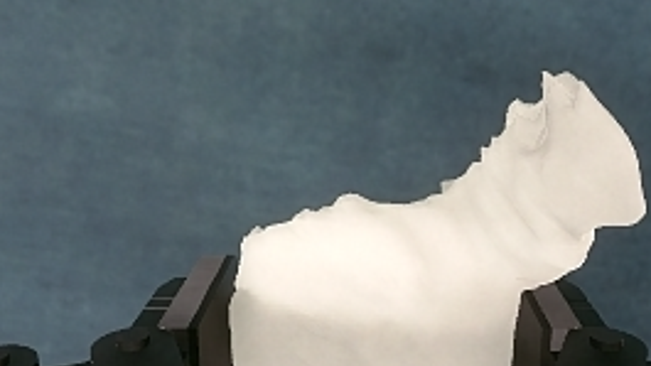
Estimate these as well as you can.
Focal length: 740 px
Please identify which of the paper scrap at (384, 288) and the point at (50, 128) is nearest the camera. paper scrap at (384, 288)
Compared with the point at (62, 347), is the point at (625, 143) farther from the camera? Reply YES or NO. NO
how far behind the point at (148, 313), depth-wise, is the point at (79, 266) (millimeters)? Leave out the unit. 107
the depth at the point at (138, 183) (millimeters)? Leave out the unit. 233
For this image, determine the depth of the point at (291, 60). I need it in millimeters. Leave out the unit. 219
